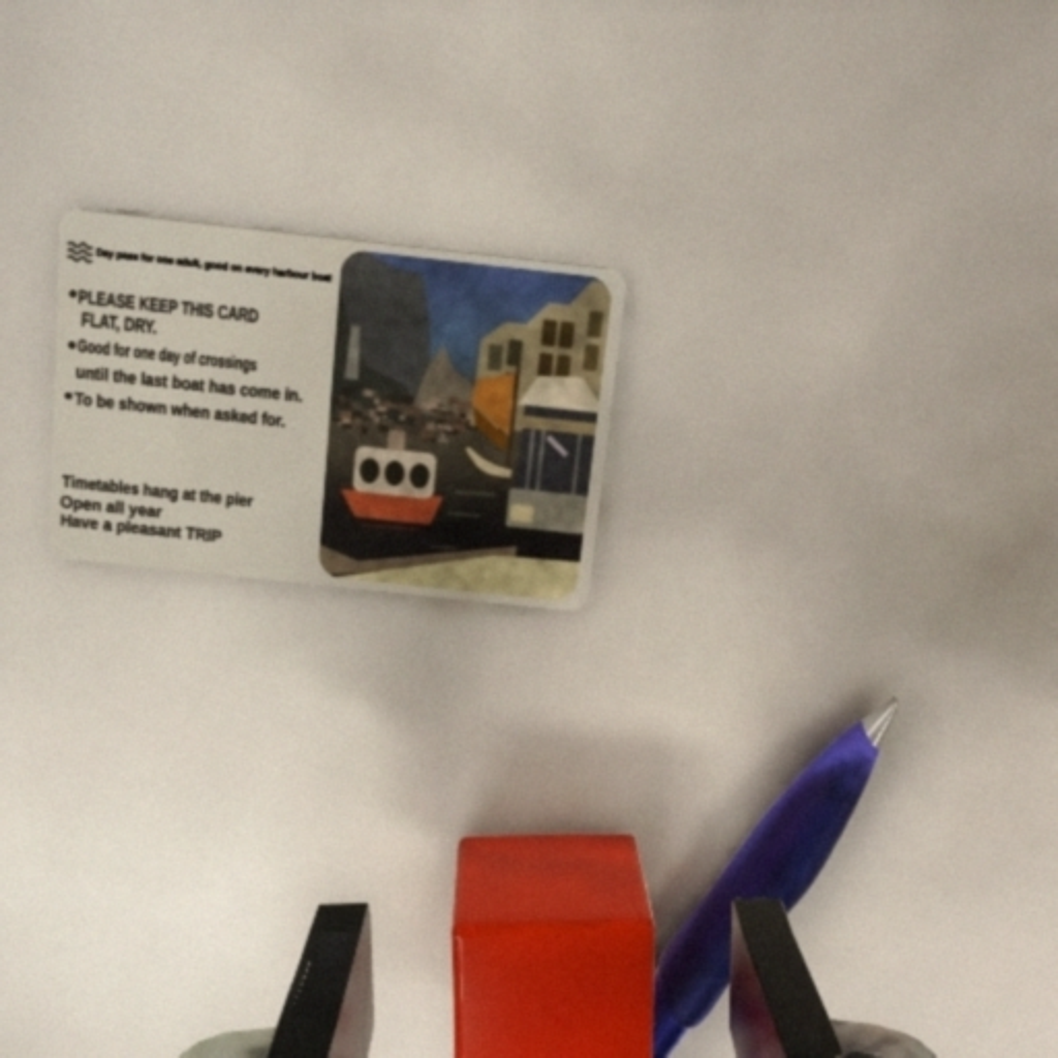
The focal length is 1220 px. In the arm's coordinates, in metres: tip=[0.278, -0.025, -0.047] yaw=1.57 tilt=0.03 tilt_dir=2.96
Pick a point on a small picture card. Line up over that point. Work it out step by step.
Small picture card: at (257, 426)
Going straight down, the gripper lands at: (546, 865)
Error right in the image: about -0.044 m
Error up in the image: about 0.075 m
Image right, in the arm's axes = (cos(yaw), sin(yaw)) = (cos(1.57), sin(1.57)) = (0.001, 1.000)
Image up, in the arm's axes = (-sin(yaw), cos(yaw)) = (-1.000, 0.001)
Move = error right * image right + error up * image up = -0.044 * (0.001, 1.000) + 0.075 * (-1.000, 0.001) = (-0.075, -0.044) m
New position = tip + move = (0.278, -0.025) + (-0.075, -0.044) = (0.203, -0.069) m
Length of the move = sqrt((-0.075)^2 + (-0.044)^2) = 0.087 m
Already lined up (within 0.02 m)? 0.087 >= 0.02, so no
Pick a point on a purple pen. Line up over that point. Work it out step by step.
Purple pen: at (819, 821)
Going straight down, the gripper lands at: (546, 865)
Error right in the image: about 0.043 m
Error up in the image: about 0.013 m
Image right, in the arm's axes = (cos(yaw), sin(yaw)) = (cos(1.57), sin(1.57)) = (0.001, 1.000)
Image up, in the arm's axes = (-sin(yaw), cos(yaw)) = (-1.000, 0.001)
Move = error right * image right + error up * image up = 0.043 * (0.001, 1.000) + 0.013 * (-1.000, 0.001) = (-0.013, 0.043) m
New position = tip + move = (0.278, -0.025) + (-0.013, 0.043) = (0.265, 0.018) m
Length of the move = sqrt((-0.013)^2 + 0.043^2) = 0.045 m
Already lined up (within 0.02 m)? 0.045 >= 0.02, so no
